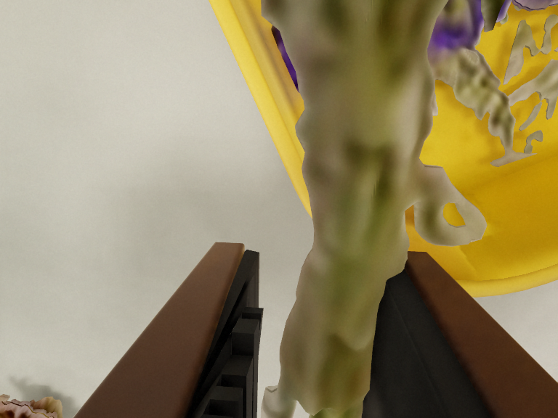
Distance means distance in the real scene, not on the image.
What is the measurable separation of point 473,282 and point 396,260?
0.227 ft

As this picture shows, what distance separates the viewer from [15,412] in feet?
0.595

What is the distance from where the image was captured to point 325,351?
55mm

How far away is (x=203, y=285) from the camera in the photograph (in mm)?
46

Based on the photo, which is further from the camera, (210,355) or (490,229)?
(490,229)

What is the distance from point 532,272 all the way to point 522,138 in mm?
66

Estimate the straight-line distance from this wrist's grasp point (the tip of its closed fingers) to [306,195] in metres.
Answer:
0.047

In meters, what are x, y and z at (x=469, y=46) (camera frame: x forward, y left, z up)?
(0.131, -0.058, 0.049)

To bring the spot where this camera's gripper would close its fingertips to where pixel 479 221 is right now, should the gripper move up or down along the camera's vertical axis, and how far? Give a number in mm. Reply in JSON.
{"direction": "up", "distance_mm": 17}

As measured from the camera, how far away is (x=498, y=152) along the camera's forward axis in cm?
15.7

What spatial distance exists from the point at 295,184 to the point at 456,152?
8.2 centimetres

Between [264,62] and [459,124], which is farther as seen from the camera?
[459,124]

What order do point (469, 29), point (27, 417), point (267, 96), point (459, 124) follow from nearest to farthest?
point (267, 96)
point (469, 29)
point (459, 124)
point (27, 417)

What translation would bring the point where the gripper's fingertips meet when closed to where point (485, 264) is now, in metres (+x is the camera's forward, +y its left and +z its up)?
(0.054, -0.050, 0.003)

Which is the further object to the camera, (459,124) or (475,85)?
(459,124)

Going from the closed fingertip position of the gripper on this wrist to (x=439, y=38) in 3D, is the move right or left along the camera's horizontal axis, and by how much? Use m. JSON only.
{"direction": "right", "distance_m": 0.042}

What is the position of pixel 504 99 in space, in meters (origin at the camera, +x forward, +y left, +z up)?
(0.136, -0.071, 0.035)

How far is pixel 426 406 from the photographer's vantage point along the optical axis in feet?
0.114

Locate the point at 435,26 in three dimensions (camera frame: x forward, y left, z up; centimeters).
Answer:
(12.3, -4.5, 5.2)

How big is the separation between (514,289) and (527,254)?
0.012 metres

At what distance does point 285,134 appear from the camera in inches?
3.95

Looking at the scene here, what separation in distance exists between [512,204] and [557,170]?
22mm

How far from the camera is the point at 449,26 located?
12.4cm

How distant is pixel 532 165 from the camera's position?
15.2 centimetres

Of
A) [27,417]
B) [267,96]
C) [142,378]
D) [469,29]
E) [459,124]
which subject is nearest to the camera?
[142,378]

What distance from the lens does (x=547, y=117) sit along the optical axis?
0.138 meters
